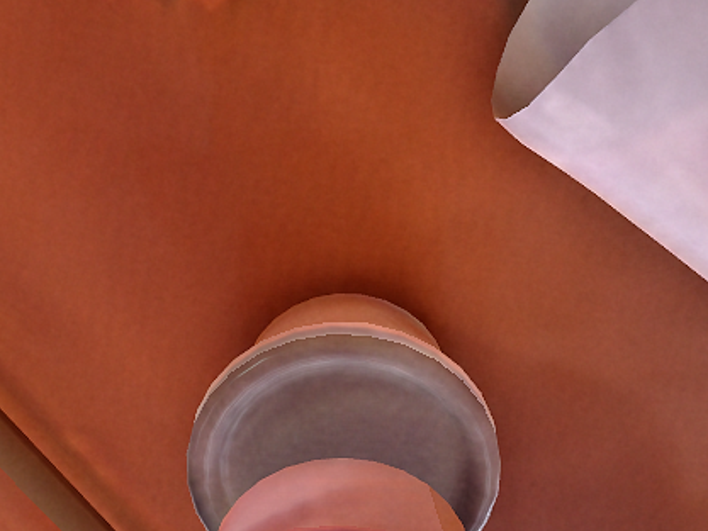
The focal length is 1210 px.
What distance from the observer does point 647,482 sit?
0.616 feet

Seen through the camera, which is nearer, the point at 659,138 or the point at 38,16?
the point at 659,138

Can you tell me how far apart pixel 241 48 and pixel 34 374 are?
2.32 inches

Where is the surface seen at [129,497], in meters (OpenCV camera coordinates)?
(-0.035, 0.037, 0.190)

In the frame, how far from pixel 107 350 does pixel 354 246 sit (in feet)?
0.131

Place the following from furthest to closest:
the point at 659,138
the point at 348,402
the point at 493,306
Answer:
1. the point at 493,306
2. the point at 348,402
3. the point at 659,138

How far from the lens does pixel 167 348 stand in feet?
0.588

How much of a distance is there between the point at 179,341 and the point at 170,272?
11 millimetres

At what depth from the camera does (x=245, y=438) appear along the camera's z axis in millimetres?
156

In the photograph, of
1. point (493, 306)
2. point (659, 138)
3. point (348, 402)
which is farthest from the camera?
point (493, 306)

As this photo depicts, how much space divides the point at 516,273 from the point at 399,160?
0.95 inches

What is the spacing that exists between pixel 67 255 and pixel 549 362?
7.2 cm

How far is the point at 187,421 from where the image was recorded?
0.184 m

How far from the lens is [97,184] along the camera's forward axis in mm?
169

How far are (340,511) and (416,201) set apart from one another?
6.0cm

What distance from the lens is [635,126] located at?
0.127 m

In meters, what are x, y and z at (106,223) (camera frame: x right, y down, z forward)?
(-0.035, -0.006, 0.171)

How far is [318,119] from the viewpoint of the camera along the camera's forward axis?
165mm

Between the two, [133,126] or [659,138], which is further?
[133,126]

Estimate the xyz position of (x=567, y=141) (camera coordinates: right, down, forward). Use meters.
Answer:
(0.023, -0.014, 0.133)

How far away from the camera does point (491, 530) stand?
19.2 centimetres

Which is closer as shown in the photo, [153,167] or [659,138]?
[659,138]

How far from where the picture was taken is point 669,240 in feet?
0.464
